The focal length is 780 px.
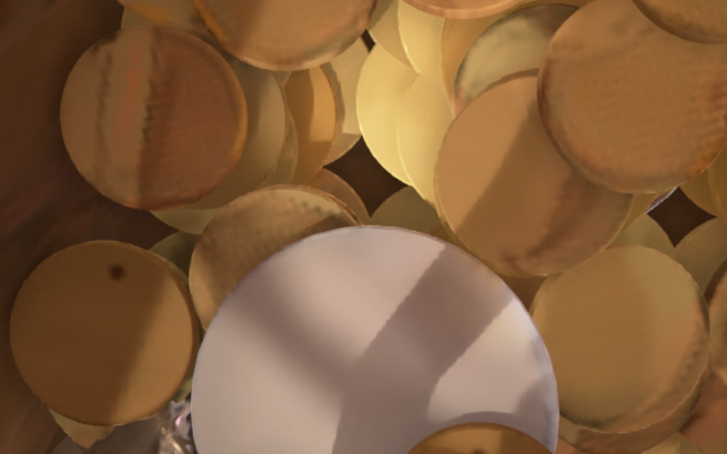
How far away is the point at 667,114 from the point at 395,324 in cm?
4.6

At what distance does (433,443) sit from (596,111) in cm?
4.9

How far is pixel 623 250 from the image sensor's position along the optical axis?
0.11 meters

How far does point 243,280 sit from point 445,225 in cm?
2.9

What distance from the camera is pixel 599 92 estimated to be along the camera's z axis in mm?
100

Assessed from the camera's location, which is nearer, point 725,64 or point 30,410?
point 725,64

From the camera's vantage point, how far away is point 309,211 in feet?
0.37

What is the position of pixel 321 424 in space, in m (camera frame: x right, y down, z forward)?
(-0.006, 0.028, 0.110)

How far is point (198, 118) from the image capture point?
0.370 feet

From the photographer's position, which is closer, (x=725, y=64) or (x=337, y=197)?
(x=725, y=64)

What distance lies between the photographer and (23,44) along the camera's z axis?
0.11 m

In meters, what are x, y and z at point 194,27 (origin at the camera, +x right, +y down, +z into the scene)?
(-0.024, -0.028, 0.111)

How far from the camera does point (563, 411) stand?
0.11m

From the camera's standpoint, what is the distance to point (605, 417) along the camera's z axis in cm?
10.9

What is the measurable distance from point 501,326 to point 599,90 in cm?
3.4

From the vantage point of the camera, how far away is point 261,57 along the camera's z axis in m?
0.11

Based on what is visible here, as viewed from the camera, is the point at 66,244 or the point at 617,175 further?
the point at 66,244
